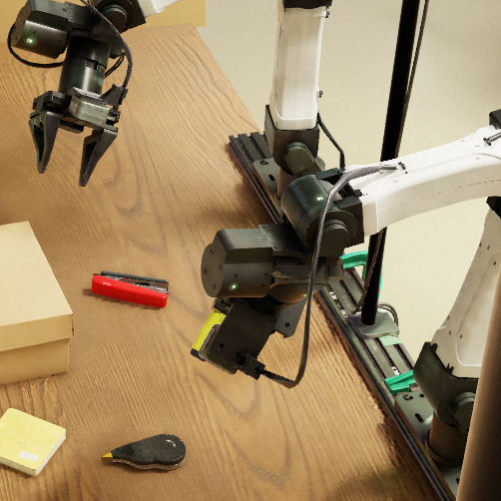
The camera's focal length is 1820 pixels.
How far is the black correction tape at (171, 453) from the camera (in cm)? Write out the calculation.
Physical size ≈ 9.3 cm
Opposite edges: (108, 452), (185, 452)
Apparent size = 185 - 108 = 77 px
Distance = focal length * physical size / apparent size = 1820 * 9.3 / 77 = 219.8 cm
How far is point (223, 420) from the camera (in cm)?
224.9
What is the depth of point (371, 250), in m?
2.288
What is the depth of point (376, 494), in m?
2.144
